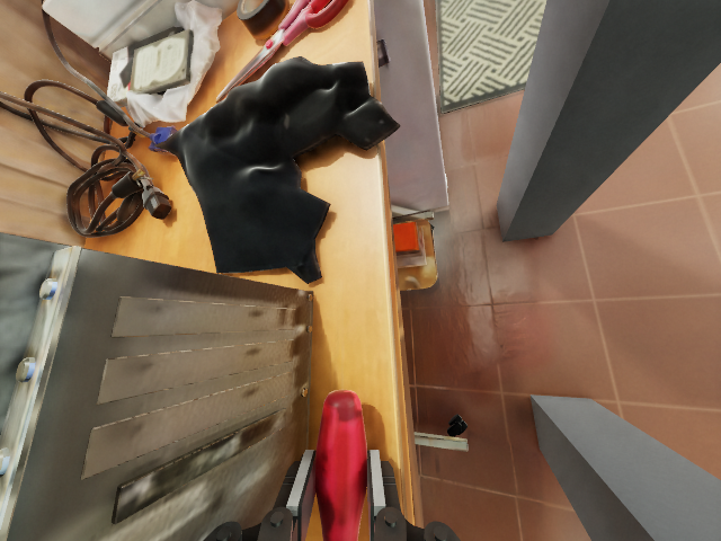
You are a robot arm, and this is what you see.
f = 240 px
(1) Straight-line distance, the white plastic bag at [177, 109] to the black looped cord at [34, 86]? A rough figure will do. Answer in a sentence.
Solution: The direct distance between the white plastic bag at [177, 109] and the black looped cord at [34, 86] works out to 19 cm.
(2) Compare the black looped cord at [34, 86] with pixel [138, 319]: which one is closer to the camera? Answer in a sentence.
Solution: Comparing the black looped cord at [34, 86] and pixel [138, 319], the smaller distance from the camera belongs to pixel [138, 319].
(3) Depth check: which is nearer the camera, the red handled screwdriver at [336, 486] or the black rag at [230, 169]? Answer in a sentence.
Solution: Of the red handled screwdriver at [336, 486] and the black rag at [230, 169], the shallower in depth is the red handled screwdriver.
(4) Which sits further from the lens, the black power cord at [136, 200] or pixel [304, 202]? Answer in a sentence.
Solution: Between the black power cord at [136, 200] and pixel [304, 202], the one that lies farther from the camera is the black power cord at [136, 200].
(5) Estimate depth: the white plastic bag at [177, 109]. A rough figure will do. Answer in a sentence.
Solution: From the lens, the white plastic bag at [177, 109] is about 32 cm away.
